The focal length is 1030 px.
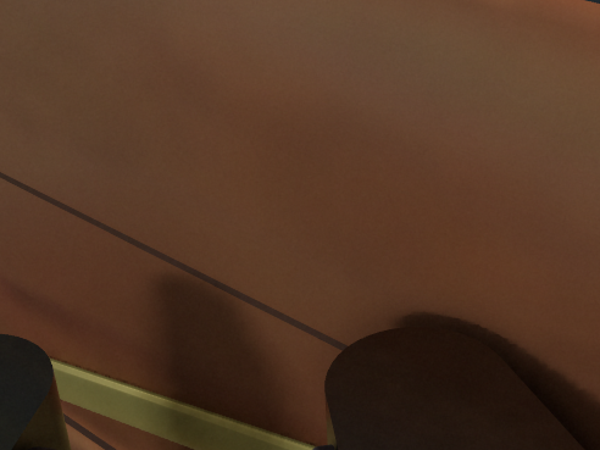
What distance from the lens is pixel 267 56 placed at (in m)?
0.132

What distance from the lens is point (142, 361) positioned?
0.600ft

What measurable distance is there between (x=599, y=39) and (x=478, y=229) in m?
0.028

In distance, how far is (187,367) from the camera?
0.569 feet

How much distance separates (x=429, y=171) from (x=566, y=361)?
27mm

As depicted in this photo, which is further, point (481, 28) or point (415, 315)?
point (415, 315)

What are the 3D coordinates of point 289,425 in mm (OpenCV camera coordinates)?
(-2, 31, 160)

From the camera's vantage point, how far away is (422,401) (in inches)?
4.35

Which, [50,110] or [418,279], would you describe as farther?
[50,110]

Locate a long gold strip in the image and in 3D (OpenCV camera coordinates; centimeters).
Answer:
[84, 384], at (-4.1, 3.0, 19.7)

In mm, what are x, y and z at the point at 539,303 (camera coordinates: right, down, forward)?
(27, 9, 117)

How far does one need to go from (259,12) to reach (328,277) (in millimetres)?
36

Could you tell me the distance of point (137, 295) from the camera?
17.5cm

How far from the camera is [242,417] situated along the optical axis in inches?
6.62

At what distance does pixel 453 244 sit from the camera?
123mm

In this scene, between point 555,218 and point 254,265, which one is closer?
point 555,218

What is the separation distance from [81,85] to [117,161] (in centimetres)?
1.3

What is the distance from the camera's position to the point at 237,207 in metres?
0.148
